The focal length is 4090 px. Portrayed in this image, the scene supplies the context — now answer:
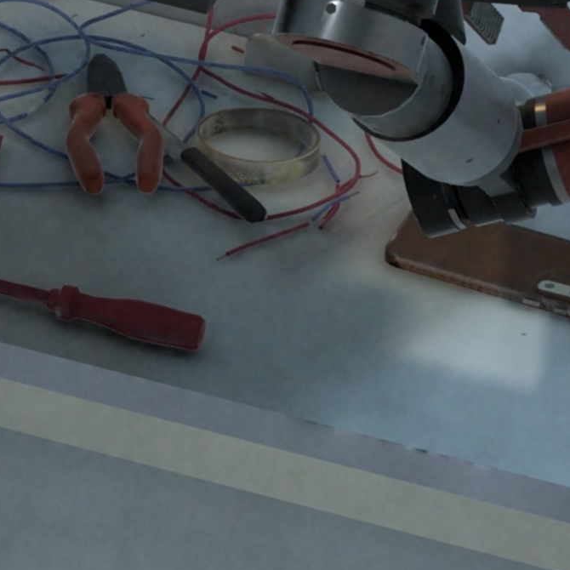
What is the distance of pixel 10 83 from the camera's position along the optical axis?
2779 mm

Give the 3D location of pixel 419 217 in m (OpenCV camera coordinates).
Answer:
(0.075, -0.038, 2.284)

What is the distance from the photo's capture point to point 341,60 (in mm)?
2000

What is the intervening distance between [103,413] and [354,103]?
38.88 inches

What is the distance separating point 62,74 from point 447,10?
0.53 metres

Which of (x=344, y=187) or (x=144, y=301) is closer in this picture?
(x=144, y=301)

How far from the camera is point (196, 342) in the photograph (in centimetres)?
250.4

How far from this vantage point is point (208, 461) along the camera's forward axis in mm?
2986

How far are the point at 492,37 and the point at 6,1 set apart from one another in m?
0.37

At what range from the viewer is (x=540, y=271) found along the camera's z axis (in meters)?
2.63

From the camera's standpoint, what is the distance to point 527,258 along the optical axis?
2.65m

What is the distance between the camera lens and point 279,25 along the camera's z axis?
1982 millimetres

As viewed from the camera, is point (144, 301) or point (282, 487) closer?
point (144, 301)

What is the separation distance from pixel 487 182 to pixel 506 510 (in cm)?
73.4

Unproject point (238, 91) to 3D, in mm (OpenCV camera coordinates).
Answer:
(-32, -132, 2793)

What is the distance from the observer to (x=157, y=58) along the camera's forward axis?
278.0 centimetres
